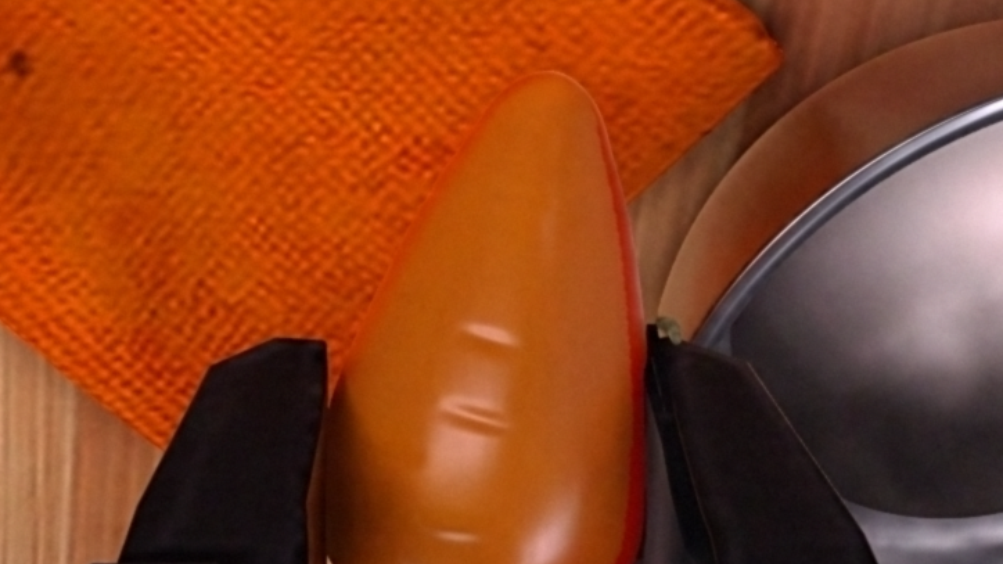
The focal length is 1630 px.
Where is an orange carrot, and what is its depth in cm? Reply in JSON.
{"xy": [503, 539], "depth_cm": 14.5}
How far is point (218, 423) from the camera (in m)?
0.147
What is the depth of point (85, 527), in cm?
25.2
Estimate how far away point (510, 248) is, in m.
0.148
